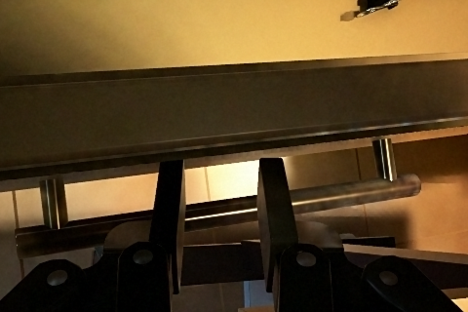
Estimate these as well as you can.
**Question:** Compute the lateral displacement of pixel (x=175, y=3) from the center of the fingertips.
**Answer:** 2.8cm to the left.

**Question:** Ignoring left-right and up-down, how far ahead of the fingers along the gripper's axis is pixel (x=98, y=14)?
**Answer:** About 16.0cm.

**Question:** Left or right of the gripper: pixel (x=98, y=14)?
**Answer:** Left.

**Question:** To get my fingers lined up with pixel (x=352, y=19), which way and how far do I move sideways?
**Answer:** 9.1cm to the right.

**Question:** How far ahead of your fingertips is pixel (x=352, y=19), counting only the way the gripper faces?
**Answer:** About 21.4cm.

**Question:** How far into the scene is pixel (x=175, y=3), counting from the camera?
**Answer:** About 31.5cm.

